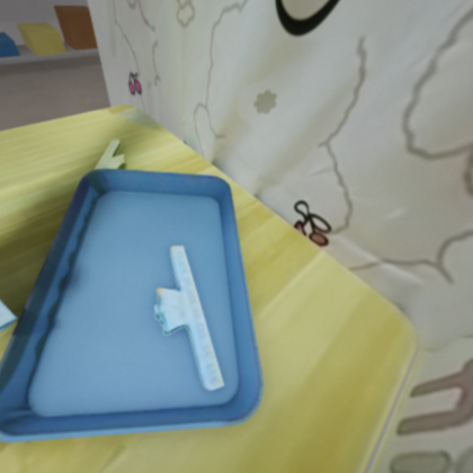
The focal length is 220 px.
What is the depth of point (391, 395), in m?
0.197
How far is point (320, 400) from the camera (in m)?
0.189
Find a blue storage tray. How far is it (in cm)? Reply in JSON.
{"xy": [115, 367], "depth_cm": 18.4}
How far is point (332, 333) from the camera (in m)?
0.224
